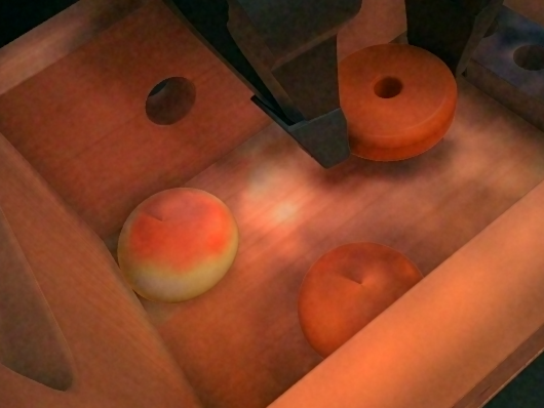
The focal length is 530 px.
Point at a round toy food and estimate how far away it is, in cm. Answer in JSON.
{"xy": [158, 240], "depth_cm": 14.7}
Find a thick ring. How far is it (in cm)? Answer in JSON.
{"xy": [383, 82], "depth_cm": 14.7}
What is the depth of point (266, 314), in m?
0.146
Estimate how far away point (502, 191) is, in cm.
15.4
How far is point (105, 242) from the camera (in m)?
0.167
